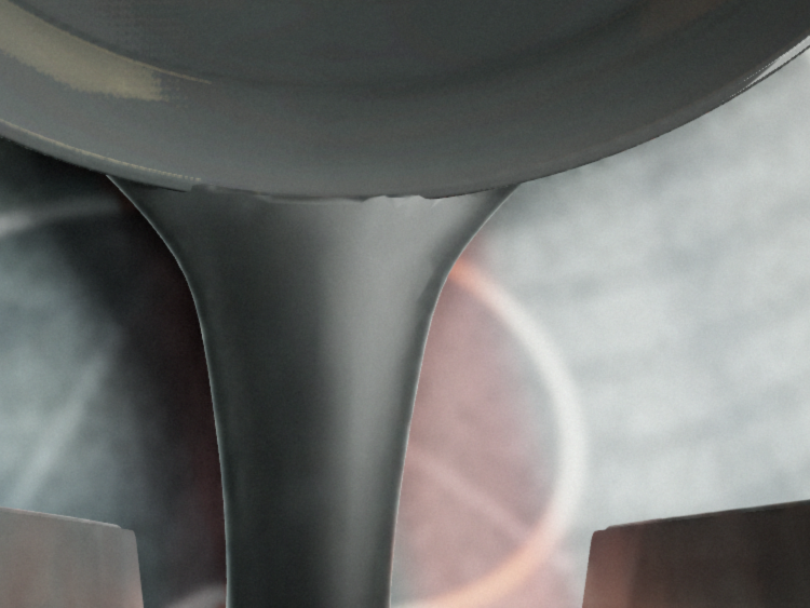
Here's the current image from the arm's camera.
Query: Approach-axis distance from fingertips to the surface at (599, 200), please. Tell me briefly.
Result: Roughly 39 millimeters.
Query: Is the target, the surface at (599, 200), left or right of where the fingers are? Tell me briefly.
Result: Right.
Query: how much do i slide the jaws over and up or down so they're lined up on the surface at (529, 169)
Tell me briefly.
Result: Jog 16 millimeters right and 33 millimeters up.
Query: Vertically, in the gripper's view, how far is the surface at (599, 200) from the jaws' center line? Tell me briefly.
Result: Estimate: 21 millimeters up.
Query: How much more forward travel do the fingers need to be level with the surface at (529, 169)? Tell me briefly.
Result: Approx. 20 millimeters.
